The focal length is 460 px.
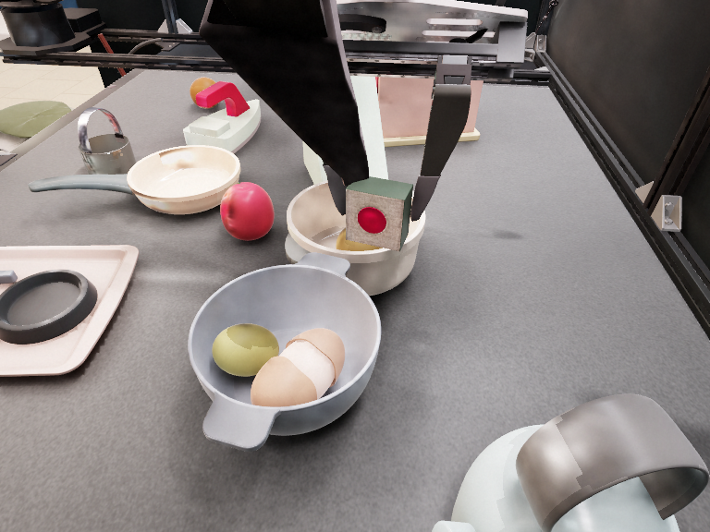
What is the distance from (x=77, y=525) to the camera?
251 millimetres

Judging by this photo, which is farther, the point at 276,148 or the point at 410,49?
the point at 276,148

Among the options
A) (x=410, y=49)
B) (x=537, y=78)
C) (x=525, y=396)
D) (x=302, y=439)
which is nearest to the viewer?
(x=410, y=49)

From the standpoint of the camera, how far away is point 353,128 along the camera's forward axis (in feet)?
0.20

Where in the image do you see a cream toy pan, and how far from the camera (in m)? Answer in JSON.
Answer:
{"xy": [200, 166], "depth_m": 0.544}

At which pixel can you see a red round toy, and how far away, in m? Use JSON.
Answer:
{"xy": [247, 204], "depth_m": 0.417}

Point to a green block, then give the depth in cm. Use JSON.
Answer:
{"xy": [385, 199], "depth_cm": 26.6}

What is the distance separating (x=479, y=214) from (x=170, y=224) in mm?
321

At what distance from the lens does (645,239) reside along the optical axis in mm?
460

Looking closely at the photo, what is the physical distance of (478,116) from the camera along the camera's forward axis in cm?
69.3

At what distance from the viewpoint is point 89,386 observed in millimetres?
320

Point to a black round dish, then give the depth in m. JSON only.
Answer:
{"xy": [40, 315], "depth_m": 0.359}

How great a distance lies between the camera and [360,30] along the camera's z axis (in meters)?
0.26

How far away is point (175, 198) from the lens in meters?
0.45

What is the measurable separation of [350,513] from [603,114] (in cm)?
62.4

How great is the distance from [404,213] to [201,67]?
28.69 inches

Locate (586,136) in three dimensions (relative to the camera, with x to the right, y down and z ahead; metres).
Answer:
(0.319, -0.179, 0.634)

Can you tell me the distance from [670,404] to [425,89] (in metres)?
0.43

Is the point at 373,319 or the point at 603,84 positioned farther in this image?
the point at 603,84

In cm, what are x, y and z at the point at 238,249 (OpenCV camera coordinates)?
(-11.2, -1.5, 43.9)

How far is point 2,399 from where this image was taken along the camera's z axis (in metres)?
0.31
